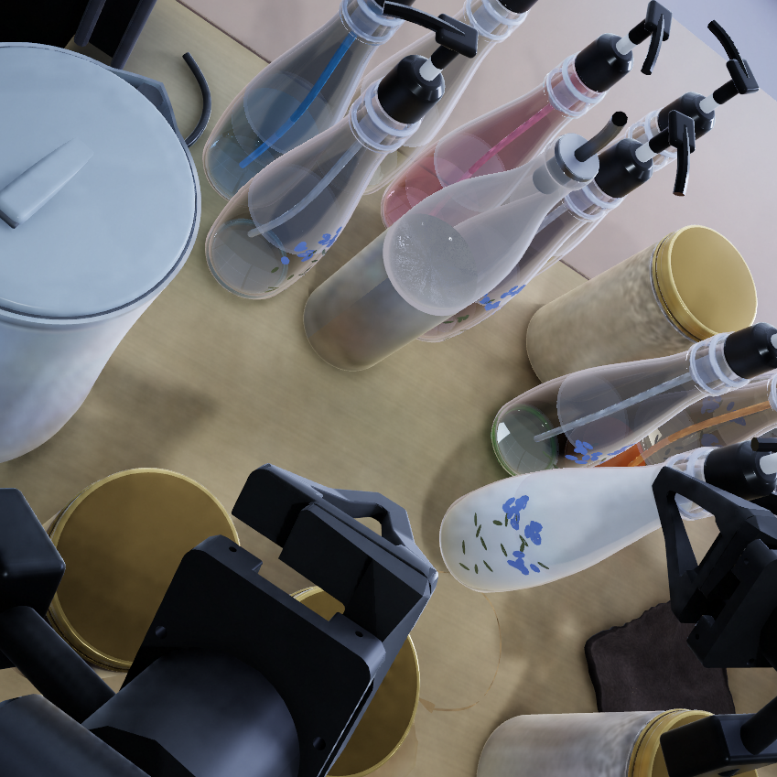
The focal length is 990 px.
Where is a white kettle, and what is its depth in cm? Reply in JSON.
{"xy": [9, 260], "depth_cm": 39.0}
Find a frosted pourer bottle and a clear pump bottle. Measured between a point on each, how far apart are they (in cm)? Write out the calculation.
Frosted pourer bottle: pixel (359, 316), depth ≈ 66.7 cm
Clear pump bottle: pixel (564, 428), depth ≈ 70.3 cm
Offset in the image plane ≈ 16.4 cm
Depth offset = 70.3 - 66.7 = 3.6 cm
Distance = sqrt(offset in the image plane^2 + depth offset^2) = sqrt(16.4^2 + 3.6^2) = 16.8 cm
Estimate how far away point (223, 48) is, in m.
0.782
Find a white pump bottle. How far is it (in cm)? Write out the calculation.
Position in the image: (498, 540)
Edge pixels: (573, 467), (592, 565)
Span in the image = sqrt((592 - 573)^2 + (565 - 467)^2) = 100 px
Physical span ≈ 5.9 cm
Depth = focal length * physical span / span in the image = 990 * 5.9 / 100 = 58.4 cm
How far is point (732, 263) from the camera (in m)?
0.734
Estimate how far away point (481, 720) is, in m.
0.695
